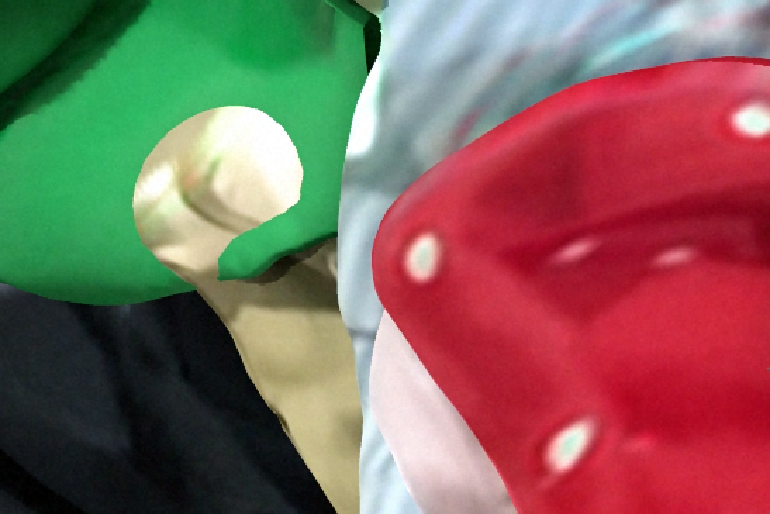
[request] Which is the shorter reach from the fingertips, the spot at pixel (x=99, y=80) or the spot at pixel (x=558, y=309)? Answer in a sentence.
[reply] Measured against the spot at pixel (x=99, y=80) and the spot at pixel (x=558, y=309), the gripper tips sit closer to the spot at pixel (x=558, y=309).
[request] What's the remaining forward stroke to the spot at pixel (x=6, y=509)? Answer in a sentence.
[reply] Along where the gripper points, the separation between its tips and the spot at pixel (x=6, y=509) is 5.3 inches.
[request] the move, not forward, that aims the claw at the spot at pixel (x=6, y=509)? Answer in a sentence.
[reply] Depth aside, aligning with the spot at pixel (x=6, y=509) needs a move of 3.1 inches left and 3.9 inches down.
